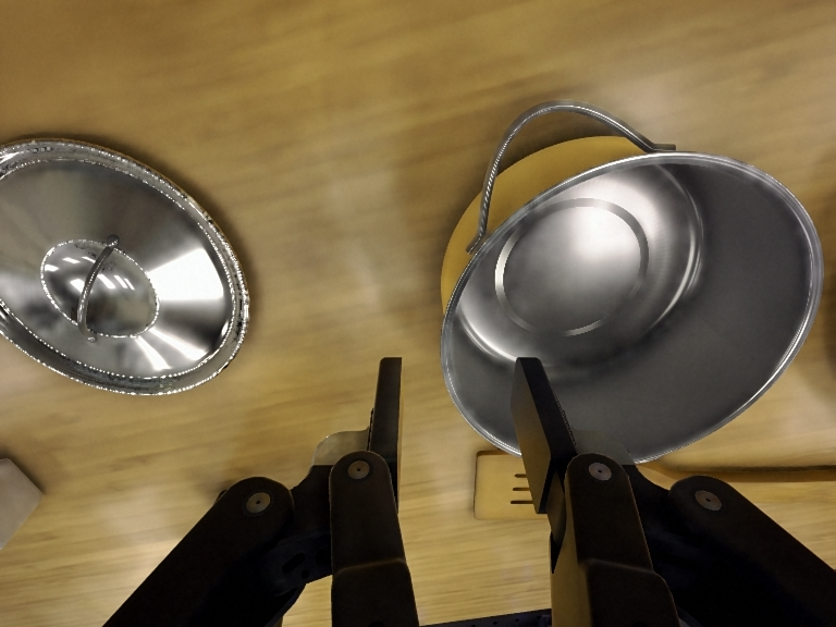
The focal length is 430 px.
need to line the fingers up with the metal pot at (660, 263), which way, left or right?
Pretty sure it's right.

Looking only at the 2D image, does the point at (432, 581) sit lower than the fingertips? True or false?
True.

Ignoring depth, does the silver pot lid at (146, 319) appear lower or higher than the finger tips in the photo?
In the photo, the silver pot lid at (146, 319) appears higher than the finger tips.

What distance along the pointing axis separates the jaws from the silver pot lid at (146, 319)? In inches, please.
2.4 in forward.

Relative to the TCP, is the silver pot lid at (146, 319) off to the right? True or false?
false

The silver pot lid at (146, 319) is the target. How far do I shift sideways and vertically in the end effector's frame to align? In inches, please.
The gripper should go 5.2 in left and 0.6 in down.

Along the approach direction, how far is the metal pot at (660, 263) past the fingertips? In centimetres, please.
About 6.9 cm, forward only.

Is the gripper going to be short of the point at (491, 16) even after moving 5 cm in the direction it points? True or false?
true

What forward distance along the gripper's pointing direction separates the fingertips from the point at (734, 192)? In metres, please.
About 0.039 m, forward only.

